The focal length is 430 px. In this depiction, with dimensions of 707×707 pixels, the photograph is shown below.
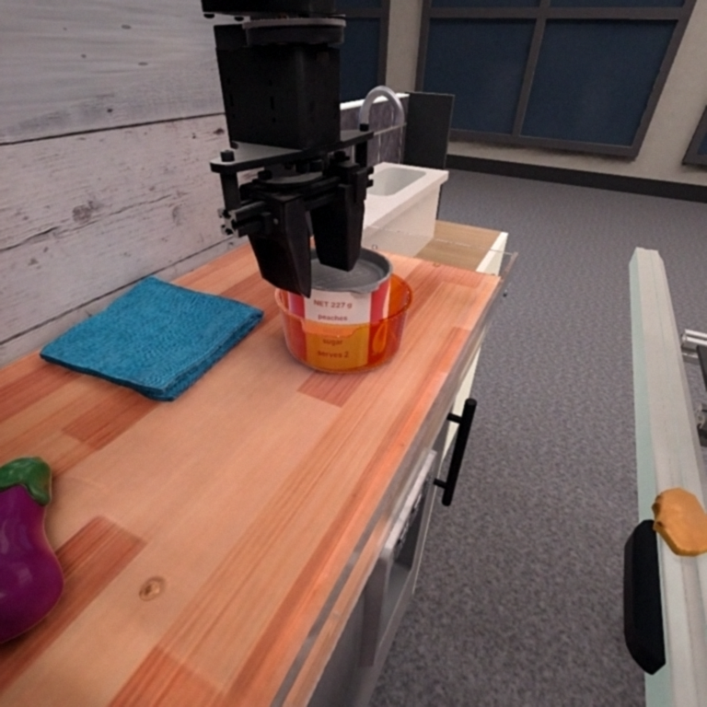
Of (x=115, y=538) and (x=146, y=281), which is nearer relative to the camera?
(x=115, y=538)

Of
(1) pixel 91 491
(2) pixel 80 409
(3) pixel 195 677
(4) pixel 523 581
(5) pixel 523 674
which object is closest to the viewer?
(3) pixel 195 677

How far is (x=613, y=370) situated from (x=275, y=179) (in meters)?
1.370

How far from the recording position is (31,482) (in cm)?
17.9

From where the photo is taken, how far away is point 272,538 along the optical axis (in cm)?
18.0

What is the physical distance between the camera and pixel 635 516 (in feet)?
2.882

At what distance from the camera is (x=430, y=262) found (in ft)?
1.353

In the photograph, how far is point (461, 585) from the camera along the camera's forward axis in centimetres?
75.8

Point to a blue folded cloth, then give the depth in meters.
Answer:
[159, 345], 0.276 meters

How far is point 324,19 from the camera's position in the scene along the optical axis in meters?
0.155

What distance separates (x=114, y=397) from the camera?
24.8 centimetres

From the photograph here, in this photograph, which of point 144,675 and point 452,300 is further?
point 452,300

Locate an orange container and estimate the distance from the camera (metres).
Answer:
(345, 347), 0.252 metres

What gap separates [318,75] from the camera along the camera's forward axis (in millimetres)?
170

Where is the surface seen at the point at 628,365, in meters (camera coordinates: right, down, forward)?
(0.832, 0.035, 1.304)

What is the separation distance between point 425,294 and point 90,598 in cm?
29.1

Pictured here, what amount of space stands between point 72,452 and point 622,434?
118.2cm

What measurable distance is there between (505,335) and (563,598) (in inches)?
33.20

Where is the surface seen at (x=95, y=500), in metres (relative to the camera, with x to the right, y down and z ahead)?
(-0.115, 0.066, 0.192)
